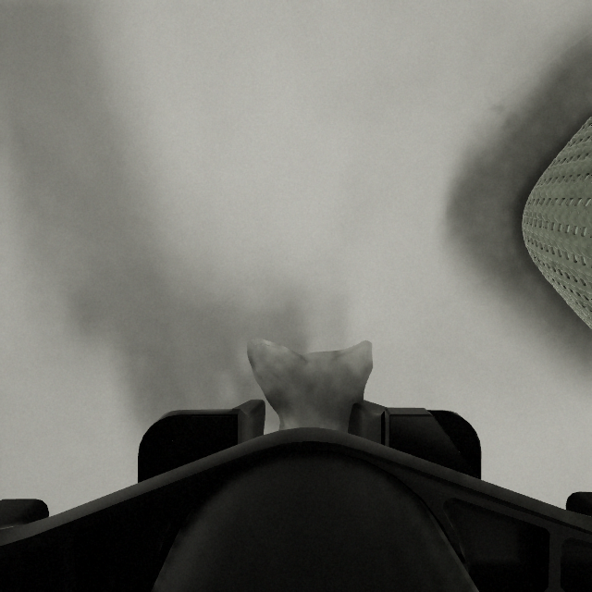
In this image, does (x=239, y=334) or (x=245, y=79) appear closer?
(x=245, y=79)

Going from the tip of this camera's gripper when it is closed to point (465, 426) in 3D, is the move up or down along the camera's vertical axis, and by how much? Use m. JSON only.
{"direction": "up", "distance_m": 0.024}

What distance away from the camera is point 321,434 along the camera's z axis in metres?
0.071

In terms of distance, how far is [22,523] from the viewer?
0.256 ft

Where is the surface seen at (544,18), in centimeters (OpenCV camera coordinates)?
(11.7, -13.1, 17.2)

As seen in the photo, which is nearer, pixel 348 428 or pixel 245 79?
pixel 348 428

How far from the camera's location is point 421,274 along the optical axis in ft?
0.675

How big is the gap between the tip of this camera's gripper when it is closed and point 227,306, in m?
0.080

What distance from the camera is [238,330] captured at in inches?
8.22

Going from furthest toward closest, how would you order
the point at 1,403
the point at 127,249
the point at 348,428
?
the point at 1,403 → the point at 127,249 → the point at 348,428

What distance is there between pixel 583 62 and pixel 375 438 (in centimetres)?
20.9

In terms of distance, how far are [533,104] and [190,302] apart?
20.5 centimetres

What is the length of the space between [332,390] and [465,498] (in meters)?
0.072

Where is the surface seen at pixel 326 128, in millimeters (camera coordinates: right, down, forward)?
(15, -83, 180)

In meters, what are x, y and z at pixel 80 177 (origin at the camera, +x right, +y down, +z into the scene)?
(-0.106, -0.058, 0.179)

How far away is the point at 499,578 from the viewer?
0.234ft

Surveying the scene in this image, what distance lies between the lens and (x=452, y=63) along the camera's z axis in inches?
6.88

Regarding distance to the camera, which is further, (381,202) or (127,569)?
(381,202)

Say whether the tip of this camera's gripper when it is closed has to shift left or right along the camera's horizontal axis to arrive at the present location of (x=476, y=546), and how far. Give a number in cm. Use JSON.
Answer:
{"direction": "right", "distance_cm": 3.3}

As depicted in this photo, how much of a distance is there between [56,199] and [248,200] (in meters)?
0.095

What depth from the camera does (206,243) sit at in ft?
0.633

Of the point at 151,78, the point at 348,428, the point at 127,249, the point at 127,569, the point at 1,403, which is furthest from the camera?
the point at 1,403

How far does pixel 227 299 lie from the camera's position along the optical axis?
0.665 ft

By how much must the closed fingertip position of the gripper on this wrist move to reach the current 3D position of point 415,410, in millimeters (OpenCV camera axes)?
(26, -28, -68)

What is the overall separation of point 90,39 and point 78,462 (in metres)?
0.233

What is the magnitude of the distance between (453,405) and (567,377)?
0.245 ft

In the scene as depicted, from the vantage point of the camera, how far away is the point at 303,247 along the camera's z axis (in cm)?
19.7
